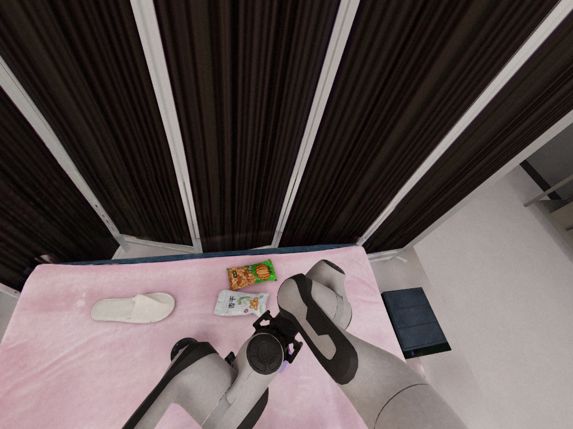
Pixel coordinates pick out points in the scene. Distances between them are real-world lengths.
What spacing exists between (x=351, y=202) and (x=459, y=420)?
1.018 meters

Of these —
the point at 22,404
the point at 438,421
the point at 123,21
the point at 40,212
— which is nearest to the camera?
the point at 438,421

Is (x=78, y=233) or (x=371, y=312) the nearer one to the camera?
(x=371, y=312)

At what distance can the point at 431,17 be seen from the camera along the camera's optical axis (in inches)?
25.42

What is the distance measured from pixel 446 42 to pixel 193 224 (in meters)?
1.261

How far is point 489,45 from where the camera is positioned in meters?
0.667

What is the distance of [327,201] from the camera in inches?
51.18

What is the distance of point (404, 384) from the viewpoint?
0.344 metres

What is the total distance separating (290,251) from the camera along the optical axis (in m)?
1.187

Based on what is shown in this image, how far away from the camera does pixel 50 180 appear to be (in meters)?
1.067

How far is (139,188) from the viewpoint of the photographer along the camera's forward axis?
1.184m

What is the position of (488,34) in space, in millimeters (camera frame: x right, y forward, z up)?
(518, 651, 462)

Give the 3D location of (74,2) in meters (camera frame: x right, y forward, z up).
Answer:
(-0.514, 0.613, 0.514)

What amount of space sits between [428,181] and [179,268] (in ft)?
3.778

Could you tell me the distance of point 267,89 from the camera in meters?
0.842

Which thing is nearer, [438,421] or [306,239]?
[438,421]

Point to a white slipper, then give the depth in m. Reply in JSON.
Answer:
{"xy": [136, 311], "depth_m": 0.919}

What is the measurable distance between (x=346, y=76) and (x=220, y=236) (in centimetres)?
110.7
